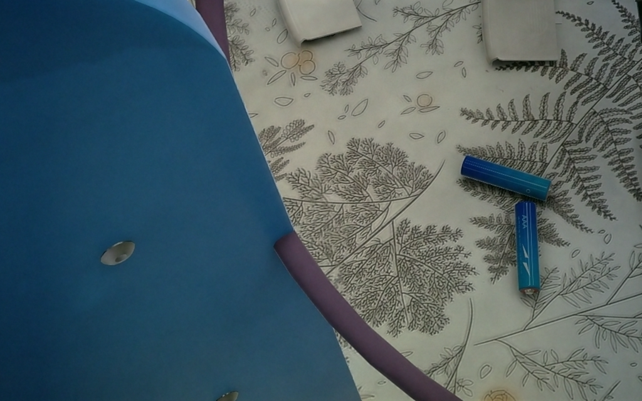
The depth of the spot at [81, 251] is thirteen inches.
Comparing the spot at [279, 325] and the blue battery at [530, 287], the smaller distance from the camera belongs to the spot at [279, 325].
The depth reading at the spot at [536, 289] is twenty-eight inches.
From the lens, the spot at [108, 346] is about fifteen inches away.
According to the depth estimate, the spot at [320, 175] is thirty inches from the camera.
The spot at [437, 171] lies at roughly thirty inches from the camera.
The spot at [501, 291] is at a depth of twenty-nine inches.
